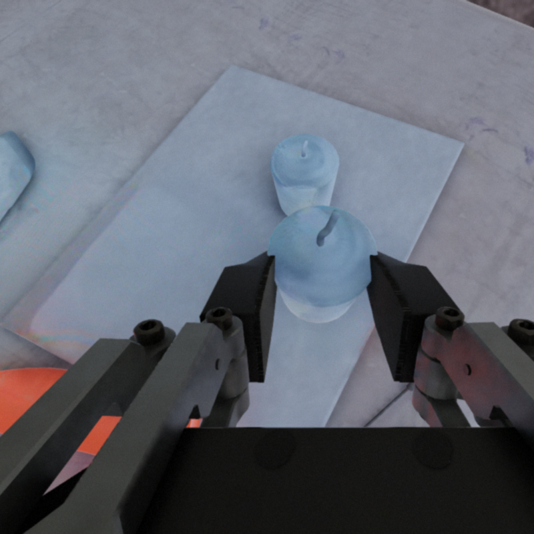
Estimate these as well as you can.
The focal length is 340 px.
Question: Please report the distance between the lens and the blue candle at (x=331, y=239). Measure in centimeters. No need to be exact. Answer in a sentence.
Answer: The z-distance from the camera to the blue candle at (x=331, y=239) is 11 cm.

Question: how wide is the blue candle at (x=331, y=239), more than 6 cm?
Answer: no

